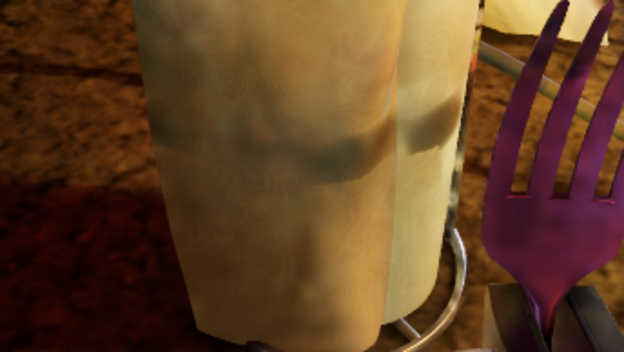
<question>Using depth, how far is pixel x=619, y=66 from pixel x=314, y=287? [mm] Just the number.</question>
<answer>258</answer>
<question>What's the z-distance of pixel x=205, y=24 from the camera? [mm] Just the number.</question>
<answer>280</answer>
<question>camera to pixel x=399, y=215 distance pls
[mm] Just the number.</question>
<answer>362</answer>
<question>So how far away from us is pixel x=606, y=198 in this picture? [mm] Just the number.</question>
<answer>150</answer>
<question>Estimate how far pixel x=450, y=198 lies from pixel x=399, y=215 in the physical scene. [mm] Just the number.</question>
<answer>74</answer>
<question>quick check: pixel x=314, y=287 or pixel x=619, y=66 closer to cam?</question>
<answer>pixel x=619, y=66</answer>
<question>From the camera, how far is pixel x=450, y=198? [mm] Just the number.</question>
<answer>427</answer>
